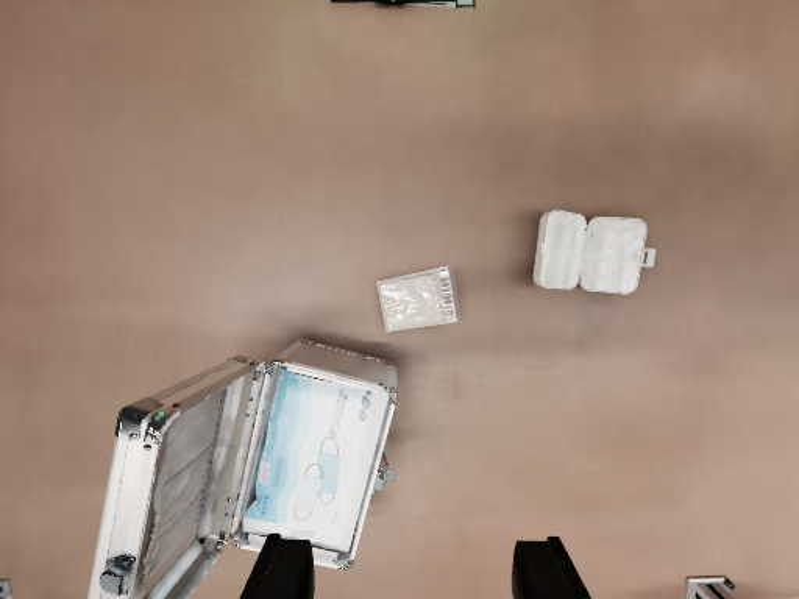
1. teleop here, will the white open case at pixel column 614, row 270 fit between the pads at 21 centimetres open? (yes/no)
Yes
2. between the silver case at pixel column 202, row 464 and the white open case at pixel column 614, row 270 which is further from camera
The white open case
3. Guess the length of the white open case at pixel column 614, row 270. Give it in cm.
Approximately 16.6 centimetres
